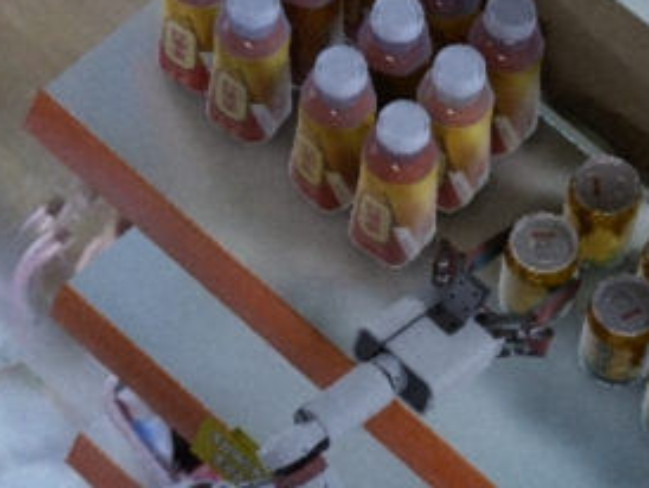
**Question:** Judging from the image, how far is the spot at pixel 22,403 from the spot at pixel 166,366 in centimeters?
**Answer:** approximately 104cm

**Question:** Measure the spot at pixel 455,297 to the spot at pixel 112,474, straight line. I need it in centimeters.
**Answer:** approximately 92cm

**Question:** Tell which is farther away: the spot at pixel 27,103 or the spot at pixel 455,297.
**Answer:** the spot at pixel 27,103

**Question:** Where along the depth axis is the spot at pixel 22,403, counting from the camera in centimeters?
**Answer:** approximately 458cm

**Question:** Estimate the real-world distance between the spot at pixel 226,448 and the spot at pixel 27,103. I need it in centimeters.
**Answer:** approximately 134cm

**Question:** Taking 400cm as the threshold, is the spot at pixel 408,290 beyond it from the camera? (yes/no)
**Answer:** no

